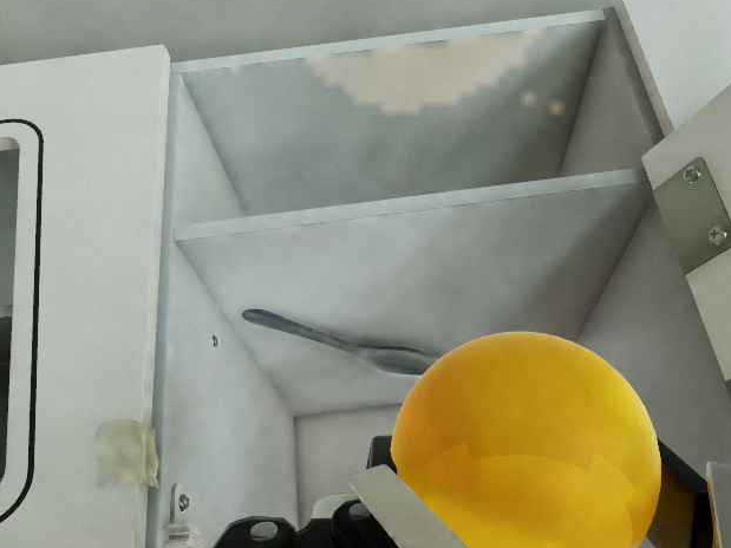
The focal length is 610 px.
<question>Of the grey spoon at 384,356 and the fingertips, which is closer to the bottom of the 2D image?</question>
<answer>the fingertips</answer>
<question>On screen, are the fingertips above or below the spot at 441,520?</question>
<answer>above</answer>
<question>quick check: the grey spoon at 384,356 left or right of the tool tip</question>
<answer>left</answer>
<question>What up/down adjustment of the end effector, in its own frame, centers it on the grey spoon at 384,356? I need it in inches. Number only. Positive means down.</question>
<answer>2</answer>
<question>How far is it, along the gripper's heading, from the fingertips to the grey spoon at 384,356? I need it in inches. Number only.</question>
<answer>10</answer>
